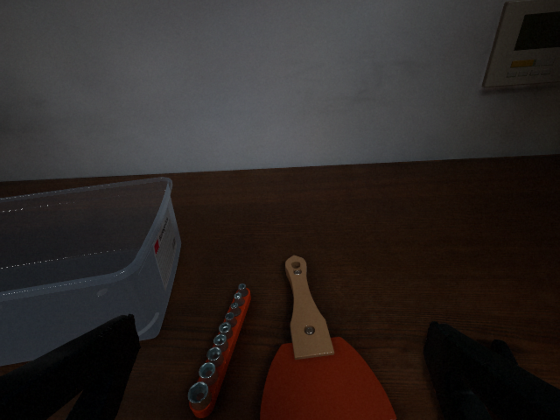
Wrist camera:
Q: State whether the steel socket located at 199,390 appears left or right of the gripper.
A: Left.
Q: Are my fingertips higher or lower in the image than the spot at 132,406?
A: Higher.
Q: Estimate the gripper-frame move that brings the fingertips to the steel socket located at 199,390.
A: 2.6 inches left; 5.6 inches down; 3.3 inches forward.
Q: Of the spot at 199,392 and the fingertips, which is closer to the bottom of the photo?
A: The spot at 199,392.
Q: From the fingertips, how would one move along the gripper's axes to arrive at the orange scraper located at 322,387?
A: 1.2 inches right; 5.4 inches down; 3.4 inches forward.
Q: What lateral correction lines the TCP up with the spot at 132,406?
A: 4.9 inches left.
